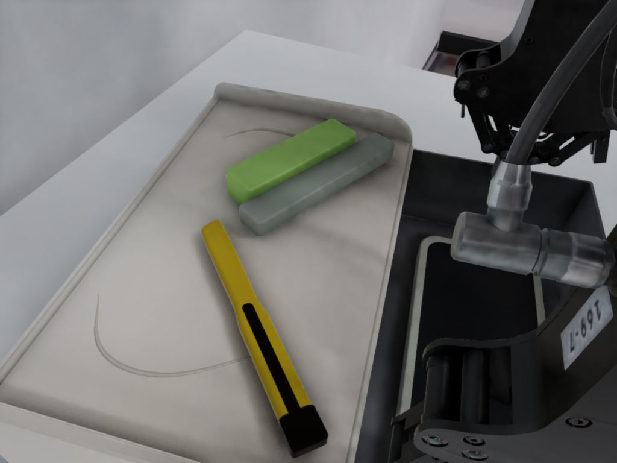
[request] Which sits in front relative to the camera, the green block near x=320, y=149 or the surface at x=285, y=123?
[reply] the green block near x=320, y=149
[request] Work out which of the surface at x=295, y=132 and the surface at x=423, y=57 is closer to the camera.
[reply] the surface at x=295, y=132
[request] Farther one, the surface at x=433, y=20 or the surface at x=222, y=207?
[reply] the surface at x=433, y=20
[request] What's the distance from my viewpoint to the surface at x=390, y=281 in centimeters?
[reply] approximately 31.4 centimetres
